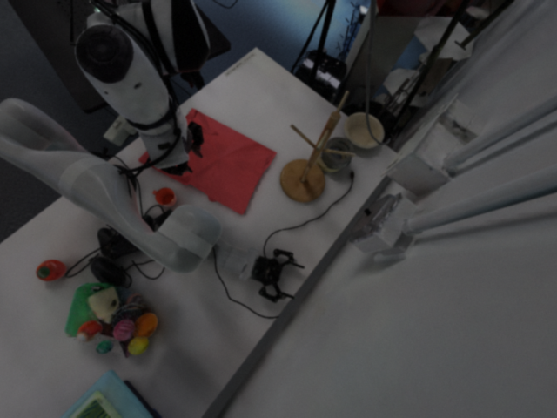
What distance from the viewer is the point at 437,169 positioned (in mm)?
459

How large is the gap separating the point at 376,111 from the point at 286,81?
2.243 feet

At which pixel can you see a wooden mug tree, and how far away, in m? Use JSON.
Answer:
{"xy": [296, 185], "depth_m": 0.802}

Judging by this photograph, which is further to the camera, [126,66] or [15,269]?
[15,269]

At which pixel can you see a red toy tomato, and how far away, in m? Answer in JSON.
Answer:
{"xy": [50, 272], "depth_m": 0.609}

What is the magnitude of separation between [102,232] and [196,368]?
476mm

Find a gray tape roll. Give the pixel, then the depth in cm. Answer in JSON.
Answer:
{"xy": [330, 162], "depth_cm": 79.5}

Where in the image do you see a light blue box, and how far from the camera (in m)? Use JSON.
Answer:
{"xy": [108, 383], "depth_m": 0.507}

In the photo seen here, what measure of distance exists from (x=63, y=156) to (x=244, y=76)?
74.5 centimetres

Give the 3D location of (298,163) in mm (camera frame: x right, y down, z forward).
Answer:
(72, -165, 827)

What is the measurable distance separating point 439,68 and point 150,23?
1301 millimetres

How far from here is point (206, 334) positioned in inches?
25.56

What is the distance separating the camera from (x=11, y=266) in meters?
0.64

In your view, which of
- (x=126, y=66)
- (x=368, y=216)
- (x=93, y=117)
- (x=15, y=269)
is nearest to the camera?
(x=126, y=66)

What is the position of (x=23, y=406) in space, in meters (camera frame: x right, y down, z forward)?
(-0.642, 0.497, 0.557)

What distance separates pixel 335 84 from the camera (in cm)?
140.8

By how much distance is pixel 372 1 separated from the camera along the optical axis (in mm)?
220

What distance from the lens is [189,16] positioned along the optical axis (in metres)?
0.33

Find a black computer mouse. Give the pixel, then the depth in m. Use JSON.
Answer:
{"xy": [116, 276], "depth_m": 0.633}

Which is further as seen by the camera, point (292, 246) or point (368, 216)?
point (292, 246)

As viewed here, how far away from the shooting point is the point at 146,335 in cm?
59.4

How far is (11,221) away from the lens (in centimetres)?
133.7
